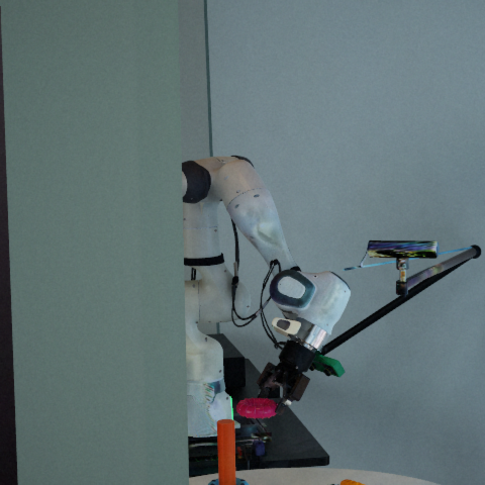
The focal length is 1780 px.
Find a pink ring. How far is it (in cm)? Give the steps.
Position in the image: (253, 410)
Edges: (236, 408), (275, 408)
Size in pixels = 275 − 236 = 39 px
True size ≈ 9.0 cm
Depth = focal length × true size ÷ size in pixels = 1780 × 9.0 ÷ 39 = 410.8 cm
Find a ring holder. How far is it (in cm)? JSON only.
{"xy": [224, 442], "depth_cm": 392.8}
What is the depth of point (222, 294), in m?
4.44
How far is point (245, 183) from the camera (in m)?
4.23
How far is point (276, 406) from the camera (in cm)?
406.2
